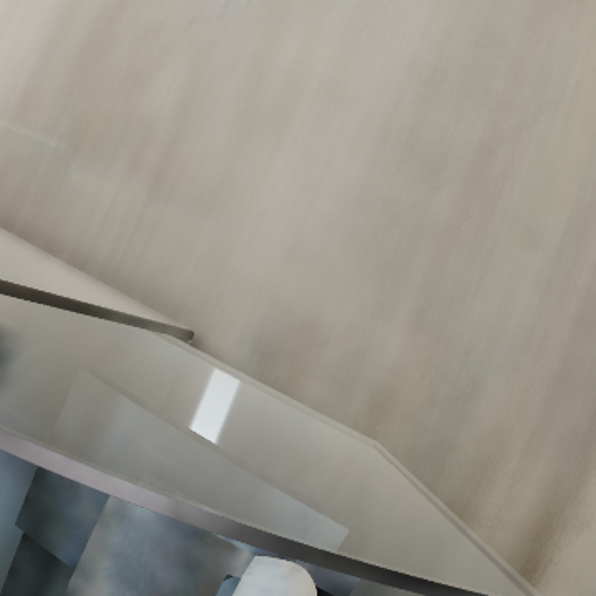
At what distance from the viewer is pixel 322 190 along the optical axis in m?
0.170

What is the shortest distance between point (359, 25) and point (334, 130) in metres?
0.035

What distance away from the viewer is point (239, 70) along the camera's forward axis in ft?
0.583

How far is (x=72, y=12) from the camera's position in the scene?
0.193 meters

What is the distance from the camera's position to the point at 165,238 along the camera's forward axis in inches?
7.00

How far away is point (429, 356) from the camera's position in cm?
16.0

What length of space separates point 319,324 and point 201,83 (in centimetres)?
8.3

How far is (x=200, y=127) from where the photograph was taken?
7.03 inches

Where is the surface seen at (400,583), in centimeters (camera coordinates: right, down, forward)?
(1.3, 3.6, 7.2)

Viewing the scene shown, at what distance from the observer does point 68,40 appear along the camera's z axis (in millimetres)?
192

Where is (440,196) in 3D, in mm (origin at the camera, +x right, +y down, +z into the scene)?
(39, -28, 163)

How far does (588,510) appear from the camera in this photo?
5.81 inches

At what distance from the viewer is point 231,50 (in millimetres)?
179

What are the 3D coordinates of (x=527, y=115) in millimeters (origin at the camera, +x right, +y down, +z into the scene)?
(65, -52, 160)
